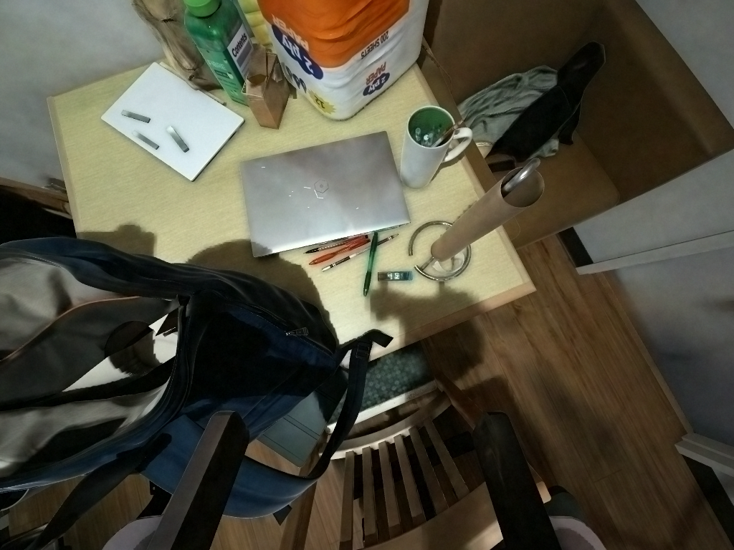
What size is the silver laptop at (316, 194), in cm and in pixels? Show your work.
Physical size ~ 34.5 cm
Endpoints: (245, 210), (399, 177)
Size in the image = sqrt((399 - 245)**2 + (210 - 177)**2) = 157 px
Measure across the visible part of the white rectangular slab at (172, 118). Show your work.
Physical size ~ 19.1 cm
Endpoints: (149, 153), (193, 89)
Size in the image = sqrt((193 - 149)**2 + (153 - 89)**2) = 78 px
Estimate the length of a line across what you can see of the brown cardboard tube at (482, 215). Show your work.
Physical size ~ 4.1 cm
Endpoints: (473, 205), (494, 229)
Size in the image = sqrt((494 - 473)**2 + (229 - 205)**2) = 32 px
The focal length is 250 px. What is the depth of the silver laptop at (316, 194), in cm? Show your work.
Depth = focal length * physical size / size in the image = 250 * 34.5 / 157 = 54.9 cm
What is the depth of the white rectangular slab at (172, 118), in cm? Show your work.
Depth = focal length * physical size / size in the image = 250 * 19.1 / 78 = 61.2 cm
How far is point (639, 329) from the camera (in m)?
1.221
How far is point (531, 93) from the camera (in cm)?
82.8
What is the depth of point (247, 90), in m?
0.515
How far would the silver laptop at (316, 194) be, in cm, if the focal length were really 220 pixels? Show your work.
Depth = focal length * physical size / size in the image = 220 * 34.5 / 157 = 48.3 cm
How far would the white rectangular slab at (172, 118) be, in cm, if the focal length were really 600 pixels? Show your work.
Depth = focal length * physical size / size in the image = 600 * 19.1 / 78 = 146.9 cm
